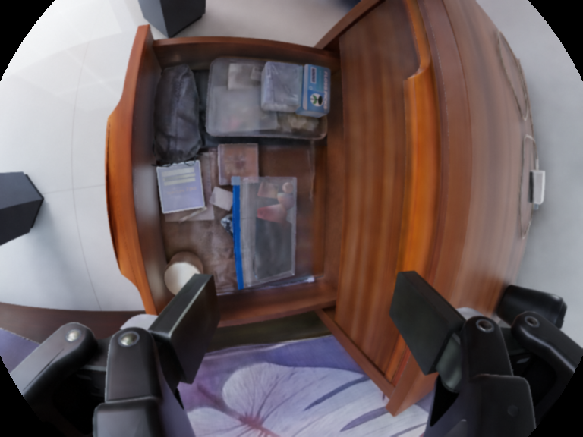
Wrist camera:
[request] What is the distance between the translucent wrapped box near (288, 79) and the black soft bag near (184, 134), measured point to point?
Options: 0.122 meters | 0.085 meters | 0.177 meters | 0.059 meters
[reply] 0.177 meters
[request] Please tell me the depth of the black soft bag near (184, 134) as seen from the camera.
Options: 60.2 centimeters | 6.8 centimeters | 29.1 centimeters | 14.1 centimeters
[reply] 29.1 centimeters
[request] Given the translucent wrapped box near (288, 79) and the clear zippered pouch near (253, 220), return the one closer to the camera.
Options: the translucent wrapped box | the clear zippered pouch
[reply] the translucent wrapped box
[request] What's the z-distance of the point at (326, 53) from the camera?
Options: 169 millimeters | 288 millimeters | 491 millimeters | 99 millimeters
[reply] 288 millimeters
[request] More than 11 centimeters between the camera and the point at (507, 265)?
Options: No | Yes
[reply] Yes
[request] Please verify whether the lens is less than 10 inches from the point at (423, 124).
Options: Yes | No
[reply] Yes
